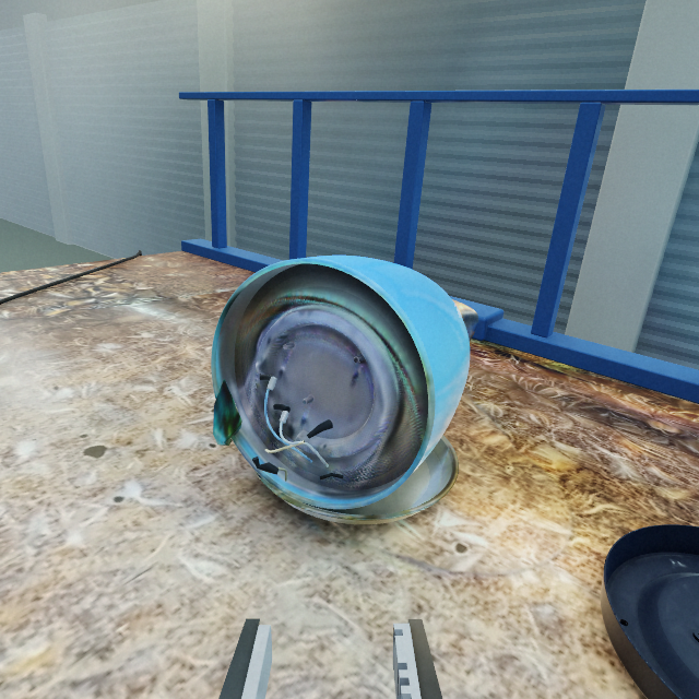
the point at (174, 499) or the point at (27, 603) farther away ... the point at (174, 499)
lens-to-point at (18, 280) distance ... 30.8 in
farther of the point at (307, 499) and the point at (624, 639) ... the point at (307, 499)
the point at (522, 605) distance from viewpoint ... 10.9 in
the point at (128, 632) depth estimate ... 9.7 in
